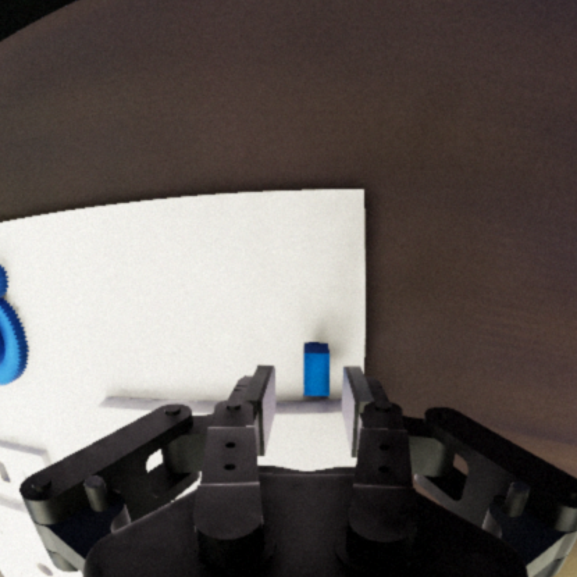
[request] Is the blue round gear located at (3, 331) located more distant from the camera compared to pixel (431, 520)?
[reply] Yes.
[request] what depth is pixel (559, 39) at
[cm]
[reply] 16.4 cm.
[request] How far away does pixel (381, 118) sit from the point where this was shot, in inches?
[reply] 7.2 in.
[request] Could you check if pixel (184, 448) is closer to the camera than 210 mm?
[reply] Yes.
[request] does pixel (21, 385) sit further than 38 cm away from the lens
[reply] No.
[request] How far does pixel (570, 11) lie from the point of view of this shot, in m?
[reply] 0.159 m.
